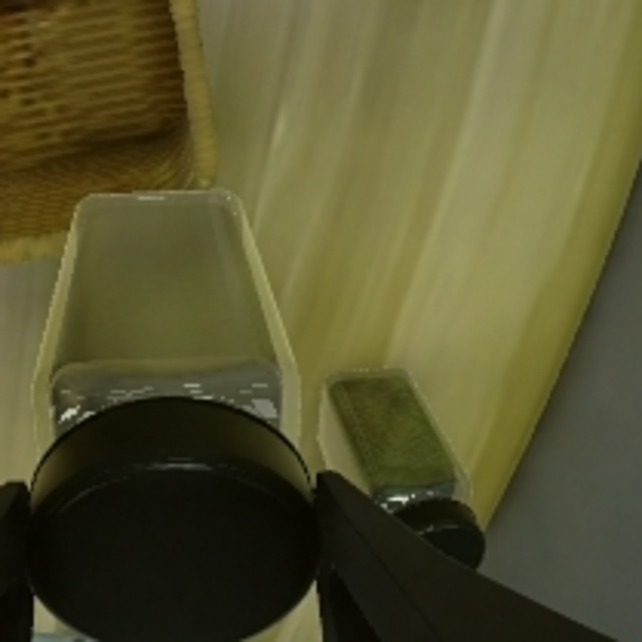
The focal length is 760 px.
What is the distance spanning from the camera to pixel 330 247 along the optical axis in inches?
12.55

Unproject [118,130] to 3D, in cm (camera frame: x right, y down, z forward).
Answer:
(-7.5, -7.1, 26.9)

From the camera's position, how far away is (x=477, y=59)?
0.294 m

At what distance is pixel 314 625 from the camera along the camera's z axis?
436mm

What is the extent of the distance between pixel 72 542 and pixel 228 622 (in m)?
0.028

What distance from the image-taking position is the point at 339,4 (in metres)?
0.272

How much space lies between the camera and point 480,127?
0.308 meters

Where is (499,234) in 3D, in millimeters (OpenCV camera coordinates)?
(80, -37, 334)

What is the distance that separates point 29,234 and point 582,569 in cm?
28.8

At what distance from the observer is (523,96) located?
0.306 m

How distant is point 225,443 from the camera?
9.7cm

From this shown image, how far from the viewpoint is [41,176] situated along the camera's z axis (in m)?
0.255
